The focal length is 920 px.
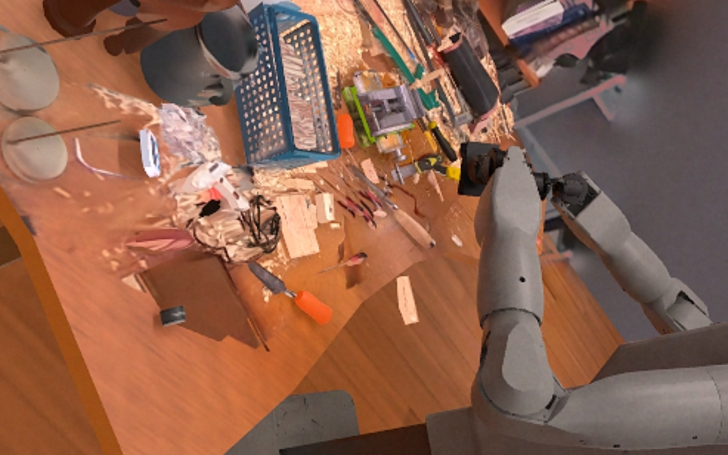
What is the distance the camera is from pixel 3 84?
50.42 inches

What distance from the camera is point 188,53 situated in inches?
56.21

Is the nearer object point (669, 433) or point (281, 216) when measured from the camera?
point (669, 433)

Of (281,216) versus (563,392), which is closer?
(563,392)

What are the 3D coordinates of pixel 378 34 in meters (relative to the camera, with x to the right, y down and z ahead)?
(0.033, -0.427, 2.047)

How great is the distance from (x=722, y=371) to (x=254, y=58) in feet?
2.863

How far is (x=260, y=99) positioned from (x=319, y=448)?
91.1 centimetres

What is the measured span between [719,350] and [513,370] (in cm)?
47.9

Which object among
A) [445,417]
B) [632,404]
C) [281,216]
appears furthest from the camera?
[445,417]

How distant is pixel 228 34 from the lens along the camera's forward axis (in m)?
1.562

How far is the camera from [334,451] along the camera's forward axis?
212.4 centimetres

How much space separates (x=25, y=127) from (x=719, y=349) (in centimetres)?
116.9

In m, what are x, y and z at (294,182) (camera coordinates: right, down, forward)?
(-0.129, -0.084, 1.723)

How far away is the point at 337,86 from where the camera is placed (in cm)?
192.1

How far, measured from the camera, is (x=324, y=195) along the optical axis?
1.760 metres

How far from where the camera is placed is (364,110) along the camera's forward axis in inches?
73.04

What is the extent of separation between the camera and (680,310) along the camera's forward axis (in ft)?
6.741

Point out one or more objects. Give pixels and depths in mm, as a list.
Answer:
- blue plastic basket [284,18]: 1694 mm
- bench vise [369,99]: 1842 mm
- pale round disc [33,136]: 1271 mm
